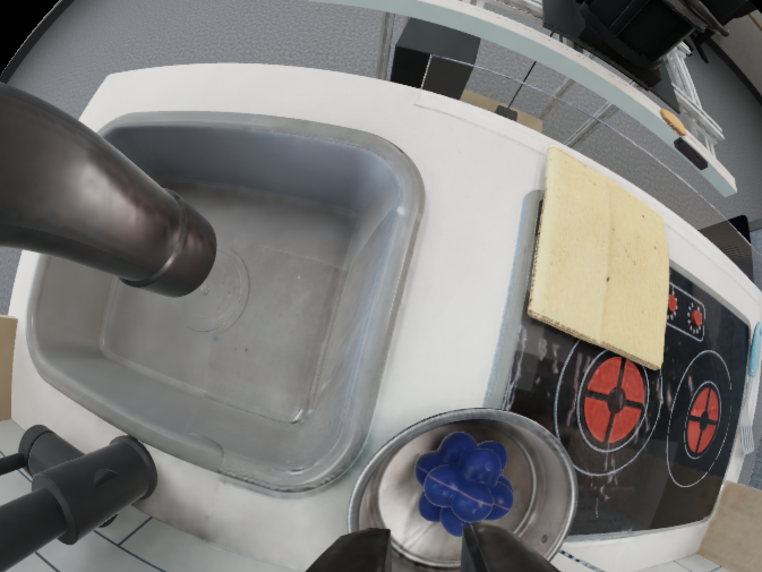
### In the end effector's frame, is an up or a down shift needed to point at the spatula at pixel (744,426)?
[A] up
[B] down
B

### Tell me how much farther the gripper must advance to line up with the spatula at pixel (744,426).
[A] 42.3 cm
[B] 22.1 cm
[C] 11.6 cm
C

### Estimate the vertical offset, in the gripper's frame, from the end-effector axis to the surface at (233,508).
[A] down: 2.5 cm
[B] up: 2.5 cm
A

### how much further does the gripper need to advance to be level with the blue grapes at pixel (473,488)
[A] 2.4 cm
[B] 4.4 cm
B

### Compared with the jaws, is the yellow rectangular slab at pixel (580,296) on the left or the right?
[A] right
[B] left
A

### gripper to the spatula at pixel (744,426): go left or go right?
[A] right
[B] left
A

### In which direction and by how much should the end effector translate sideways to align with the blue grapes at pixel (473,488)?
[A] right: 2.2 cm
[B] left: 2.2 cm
A

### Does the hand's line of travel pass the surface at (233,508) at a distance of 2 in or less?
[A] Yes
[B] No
B

